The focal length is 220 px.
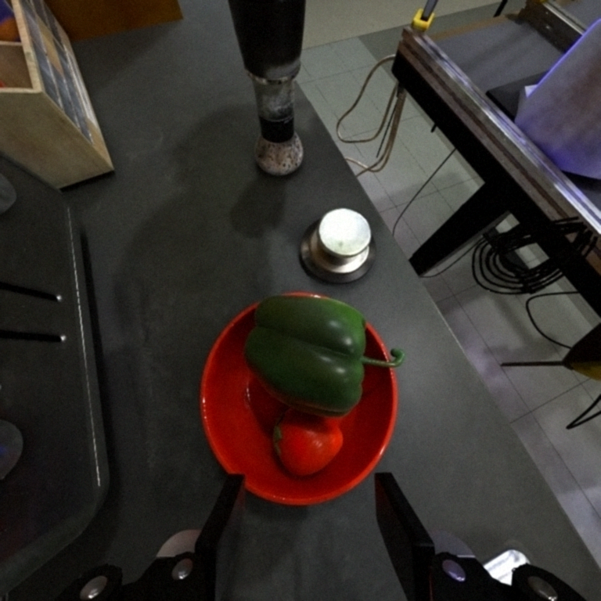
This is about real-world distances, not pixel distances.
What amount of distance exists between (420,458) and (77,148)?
1.507ft

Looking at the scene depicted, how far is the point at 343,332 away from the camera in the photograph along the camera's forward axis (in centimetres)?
13.0

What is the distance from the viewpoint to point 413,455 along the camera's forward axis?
0.634 feet

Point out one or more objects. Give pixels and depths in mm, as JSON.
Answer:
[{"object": "pepper grinder", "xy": [275, 109], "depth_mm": 215}, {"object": "red fruit", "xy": [299, 437], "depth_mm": 147}, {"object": "drain stopper", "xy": [348, 250], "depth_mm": 202}, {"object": "green bell pepper", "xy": [298, 363], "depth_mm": 126}]

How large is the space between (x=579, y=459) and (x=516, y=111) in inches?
56.73

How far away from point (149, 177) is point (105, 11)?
316 millimetres

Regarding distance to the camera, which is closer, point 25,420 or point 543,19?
point 25,420

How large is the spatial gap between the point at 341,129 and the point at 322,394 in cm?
183.5

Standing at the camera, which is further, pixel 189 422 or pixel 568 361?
pixel 568 361

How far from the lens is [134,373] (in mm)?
208

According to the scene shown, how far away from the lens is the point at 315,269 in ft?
0.76

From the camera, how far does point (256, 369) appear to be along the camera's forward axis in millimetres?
147

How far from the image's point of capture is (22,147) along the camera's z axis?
0.22 m

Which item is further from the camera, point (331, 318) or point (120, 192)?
point (120, 192)

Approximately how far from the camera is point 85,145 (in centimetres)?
23.8

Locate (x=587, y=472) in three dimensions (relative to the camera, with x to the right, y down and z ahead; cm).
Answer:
(121.0, 72.4, 93.0)

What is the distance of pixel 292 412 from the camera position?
0.16 meters

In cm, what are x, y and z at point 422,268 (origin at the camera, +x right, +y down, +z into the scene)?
(38.3, -10.0, 69.4)
